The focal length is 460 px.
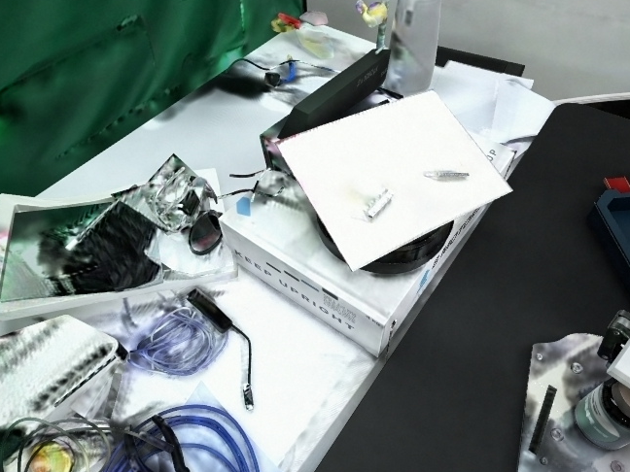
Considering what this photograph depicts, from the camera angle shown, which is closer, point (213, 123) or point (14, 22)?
point (14, 22)

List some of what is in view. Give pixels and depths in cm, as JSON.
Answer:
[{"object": "bottle", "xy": [590, 412], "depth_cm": 55.8}, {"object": "white cardboard box", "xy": [287, 251], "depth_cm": 70.1}, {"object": "purple coiled cable", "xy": [144, 354], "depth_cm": 71.6}, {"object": "white flat panel", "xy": [372, 202], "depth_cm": 63.6}]

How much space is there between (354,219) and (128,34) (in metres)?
0.761

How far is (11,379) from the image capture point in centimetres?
66.0

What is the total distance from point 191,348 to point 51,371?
19.6 cm

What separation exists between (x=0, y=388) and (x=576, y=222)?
3.113 ft

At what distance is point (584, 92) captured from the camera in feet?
5.552

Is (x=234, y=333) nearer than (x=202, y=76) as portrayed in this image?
Yes

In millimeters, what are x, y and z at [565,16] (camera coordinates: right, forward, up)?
(848, 1530, 746)

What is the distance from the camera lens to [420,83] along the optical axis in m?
1.025

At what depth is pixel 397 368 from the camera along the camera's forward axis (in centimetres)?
67.4

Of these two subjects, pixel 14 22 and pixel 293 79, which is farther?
pixel 293 79

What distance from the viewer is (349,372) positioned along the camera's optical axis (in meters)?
0.701

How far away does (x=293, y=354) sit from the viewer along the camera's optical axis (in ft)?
2.368

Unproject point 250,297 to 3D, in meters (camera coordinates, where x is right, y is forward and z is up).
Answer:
(-0.110, 0.786, -0.105)

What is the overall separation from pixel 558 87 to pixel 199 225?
154.4cm

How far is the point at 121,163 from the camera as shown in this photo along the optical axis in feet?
3.291

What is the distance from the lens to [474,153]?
0.714 m
